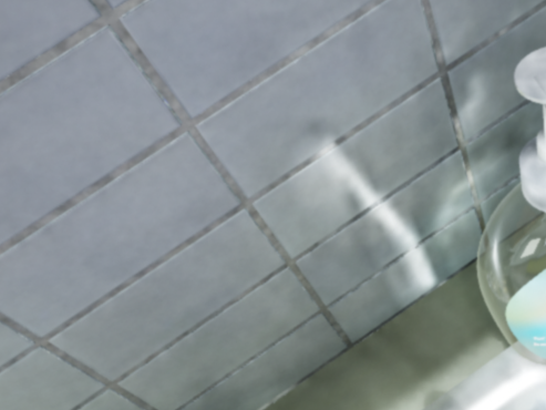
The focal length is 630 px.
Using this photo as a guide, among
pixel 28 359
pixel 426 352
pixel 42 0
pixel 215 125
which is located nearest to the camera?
pixel 42 0

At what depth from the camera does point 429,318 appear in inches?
14.07

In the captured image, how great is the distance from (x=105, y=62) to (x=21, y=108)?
0.093 feet

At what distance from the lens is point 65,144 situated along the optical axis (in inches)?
8.29

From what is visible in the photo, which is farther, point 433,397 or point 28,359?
point 433,397

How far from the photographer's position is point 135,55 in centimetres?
20.2

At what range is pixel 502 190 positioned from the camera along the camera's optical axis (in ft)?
1.089

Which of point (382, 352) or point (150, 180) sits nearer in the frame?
point (150, 180)

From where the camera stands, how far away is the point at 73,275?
0.806ft

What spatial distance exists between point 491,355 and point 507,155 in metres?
0.107

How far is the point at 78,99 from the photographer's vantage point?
20.3 cm

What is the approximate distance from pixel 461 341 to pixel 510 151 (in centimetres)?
10.8

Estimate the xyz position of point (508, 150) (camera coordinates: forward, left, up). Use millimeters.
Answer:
(312, -119, 28)

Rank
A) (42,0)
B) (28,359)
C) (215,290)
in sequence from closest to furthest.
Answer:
(42,0), (28,359), (215,290)

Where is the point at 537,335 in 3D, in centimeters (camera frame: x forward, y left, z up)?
(27.3, -11.7, -5.8)

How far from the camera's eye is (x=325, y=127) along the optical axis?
0.252m

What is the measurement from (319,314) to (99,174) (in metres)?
0.153

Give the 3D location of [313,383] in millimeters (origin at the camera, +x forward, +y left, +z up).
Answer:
(363, -24, -103)

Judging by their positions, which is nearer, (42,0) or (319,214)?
(42,0)

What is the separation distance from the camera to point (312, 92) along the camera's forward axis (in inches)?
9.41

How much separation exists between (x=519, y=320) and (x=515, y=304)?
13mm

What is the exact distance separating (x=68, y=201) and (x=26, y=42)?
0.060 meters

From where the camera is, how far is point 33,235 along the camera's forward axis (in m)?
0.228
